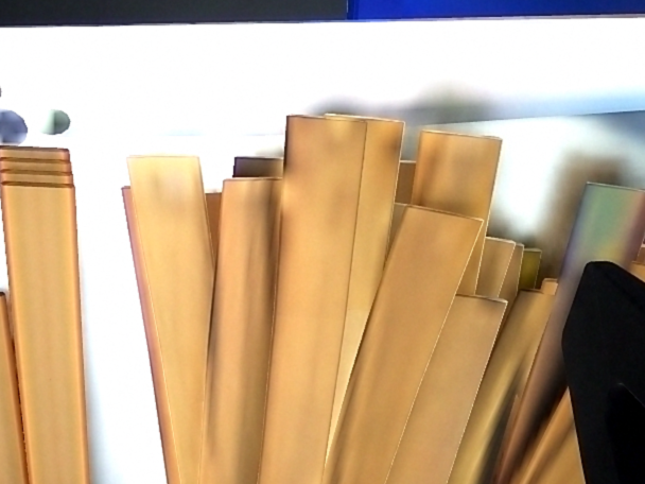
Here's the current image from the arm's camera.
The z-distance from the camera to the point at <173, 273> is 243 millimetres.
Horizontally, the light brown stick at <382, 199> is offset from the gripper to the right.
Measured against the claw, the point at <79, 206> lies left.
Laterally, the point at <173, 273> lies away from the gripper tips by 12 millimetres left.
To grasp the point at <414, 17>, the jaws have to slide right.
